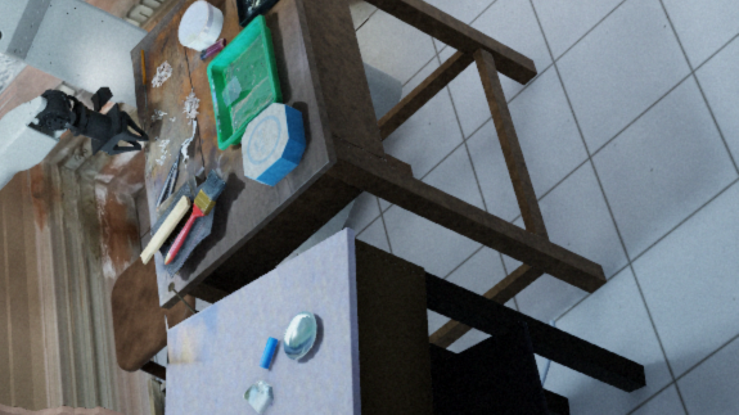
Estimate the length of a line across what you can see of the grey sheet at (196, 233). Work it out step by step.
True size ≈ 16.8 cm
Opposite edges: (169, 276), (215, 206)
Apparent size = √((215 − 169)² + (276 − 206)²) = 84 px
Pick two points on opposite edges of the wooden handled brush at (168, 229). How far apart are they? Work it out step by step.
True size ≈ 16.3 cm
Opposite edges: (144, 264), (190, 200)
Apparent size = √((190 − 144)² + (264 − 200)²) = 79 px
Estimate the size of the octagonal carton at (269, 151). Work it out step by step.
True size ≈ 15.3 cm
Opposite edges: (257, 181), (289, 106)
Apparent size = √((289 − 257)² + (181 − 106)²) = 82 px
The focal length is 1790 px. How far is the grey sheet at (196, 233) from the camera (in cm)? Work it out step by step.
Distance = focal length × true size ÷ apparent size = 1790 × 16.8 ÷ 84 = 358.0 cm
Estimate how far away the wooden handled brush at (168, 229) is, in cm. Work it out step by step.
Distance = focal length × true size ÷ apparent size = 1790 × 16.3 ÷ 79 = 369.3 cm
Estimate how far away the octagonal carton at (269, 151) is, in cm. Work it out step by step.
Distance = focal length × true size ÷ apparent size = 1790 × 15.3 ÷ 82 = 334.0 cm
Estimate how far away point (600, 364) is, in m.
3.478
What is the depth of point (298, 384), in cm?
308.1
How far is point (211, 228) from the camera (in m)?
3.436
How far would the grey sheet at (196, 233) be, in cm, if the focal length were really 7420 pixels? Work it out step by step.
Distance = focal length × true size ÷ apparent size = 7420 × 16.8 ÷ 84 = 1484.0 cm
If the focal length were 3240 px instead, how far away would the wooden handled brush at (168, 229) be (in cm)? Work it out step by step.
Distance = focal length × true size ÷ apparent size = 3240 × 16.3 ÷ 79 = 668.5 cm
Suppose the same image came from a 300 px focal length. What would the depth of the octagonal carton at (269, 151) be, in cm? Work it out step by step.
Distance = focal length × true size ÷ apparent size = 300 × 15.3 ÷ 82 = 56.0 cm
